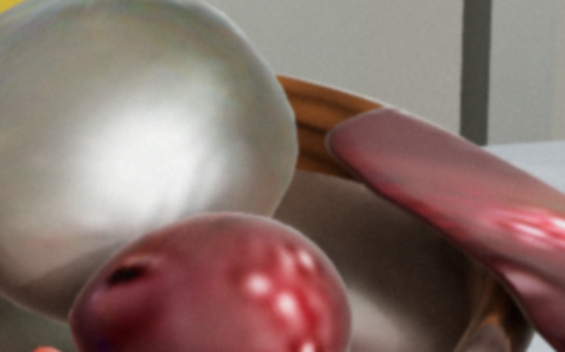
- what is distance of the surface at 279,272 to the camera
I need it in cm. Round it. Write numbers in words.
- twenty-five centimetres
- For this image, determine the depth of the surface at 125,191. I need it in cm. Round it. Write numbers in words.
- twenty-seven centimetres
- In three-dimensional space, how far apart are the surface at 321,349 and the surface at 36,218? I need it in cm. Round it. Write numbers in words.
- four centimetres
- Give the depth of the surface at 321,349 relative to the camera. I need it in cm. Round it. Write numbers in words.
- twenty-five centimetres
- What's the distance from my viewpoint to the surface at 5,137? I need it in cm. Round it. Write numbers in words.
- twenty-seven centimetres
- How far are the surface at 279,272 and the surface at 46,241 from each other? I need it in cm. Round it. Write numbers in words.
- four centimetres
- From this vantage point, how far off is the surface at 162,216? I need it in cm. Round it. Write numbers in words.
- twenty-seven centimetres
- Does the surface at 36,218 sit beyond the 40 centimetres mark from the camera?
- no
